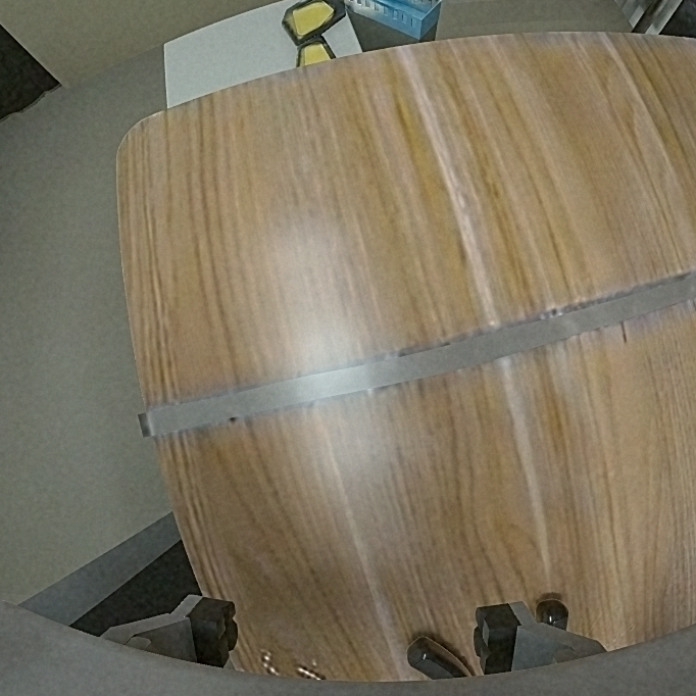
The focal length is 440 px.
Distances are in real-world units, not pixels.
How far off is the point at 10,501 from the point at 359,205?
1666 millimetres

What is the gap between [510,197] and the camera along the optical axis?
245 millimetres

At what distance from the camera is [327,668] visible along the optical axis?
0.24m

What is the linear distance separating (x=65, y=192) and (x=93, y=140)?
0.673 feet

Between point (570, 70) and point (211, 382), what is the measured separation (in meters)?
0.33

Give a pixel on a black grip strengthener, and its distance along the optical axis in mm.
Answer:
[433, 662], 208 mm

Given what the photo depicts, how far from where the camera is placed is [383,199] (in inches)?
9.86

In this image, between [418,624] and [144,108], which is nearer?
[418,624]

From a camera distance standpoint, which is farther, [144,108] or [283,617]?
[144,108]

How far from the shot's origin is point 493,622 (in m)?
0.10

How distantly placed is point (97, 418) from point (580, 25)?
83.70 inches

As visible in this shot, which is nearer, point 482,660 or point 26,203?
point 482,660

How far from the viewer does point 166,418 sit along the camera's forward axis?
253mm

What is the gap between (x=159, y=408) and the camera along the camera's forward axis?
25.3cm

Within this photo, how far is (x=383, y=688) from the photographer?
0.224 ft

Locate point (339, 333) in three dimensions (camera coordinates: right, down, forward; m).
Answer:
(-0.005, -0.008, 0.248)

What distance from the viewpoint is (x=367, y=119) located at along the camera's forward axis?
0.25 m

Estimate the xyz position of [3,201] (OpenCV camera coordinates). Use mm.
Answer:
(-1341, -530, 1255)

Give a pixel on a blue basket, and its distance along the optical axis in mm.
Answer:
(399, 6), 839 mm
